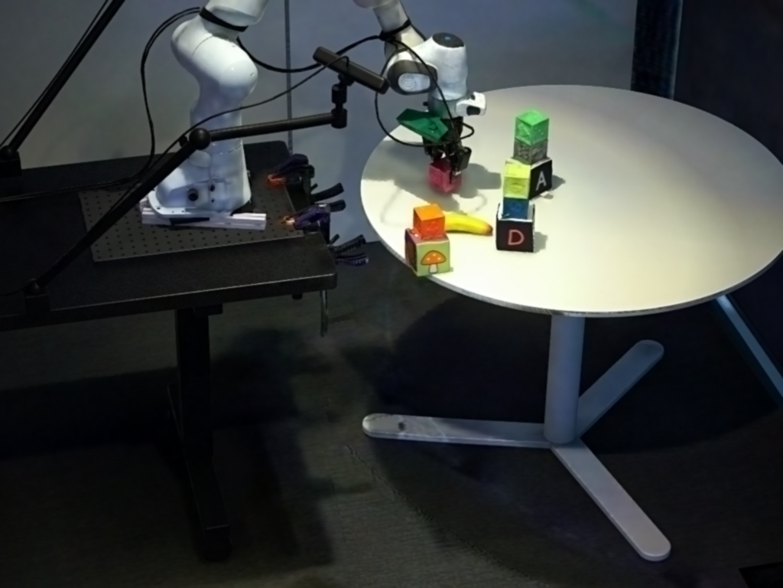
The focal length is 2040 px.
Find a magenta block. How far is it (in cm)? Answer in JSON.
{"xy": [440, 172], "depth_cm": 461.8}
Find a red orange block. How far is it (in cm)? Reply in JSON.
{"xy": [423, 223], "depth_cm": 431.8}
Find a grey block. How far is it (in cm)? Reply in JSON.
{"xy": [520, 147], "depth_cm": 460.7}
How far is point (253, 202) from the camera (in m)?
4.533
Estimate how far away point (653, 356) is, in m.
5.356
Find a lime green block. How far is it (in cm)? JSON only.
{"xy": [513, 187], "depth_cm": 437.5}
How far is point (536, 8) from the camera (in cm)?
554.5
